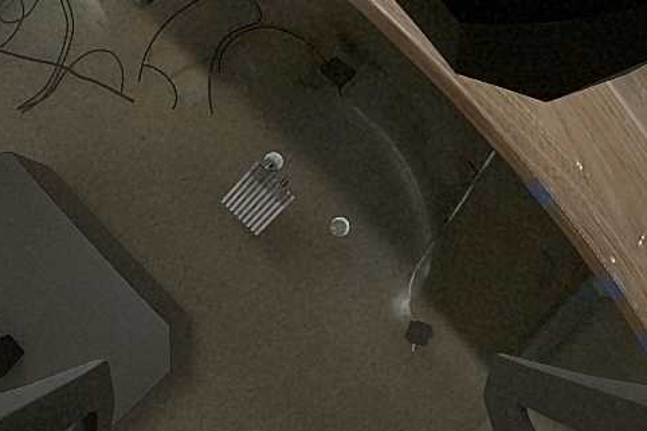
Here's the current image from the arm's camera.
find the forward offset of the spot at pixel <587, 223> from the fingertips along the approach axis
Answer: Along where the gripper points, the separation between its tips and the spot at pixel <587, 223> is 20.2 centimeters.
What's the forward offset of the spot at pixel <604, 247> from the fingertips along the tool axis?
Answer: The approach-axis offset between the TCP and the spot at pixel <604, 247> is 19.6 centimeters.
To center the gripper on the spot at pixel <604, 247>, go left or right?
Answer: To center on the spot at pixel <604, 247>, the arm must translate right.
Test item: indicate whether the spot at pixel <587, 223> is located left or right of the gripper.
Answer: The spot at pixel <587, 223> is positioned to the gripper's right.
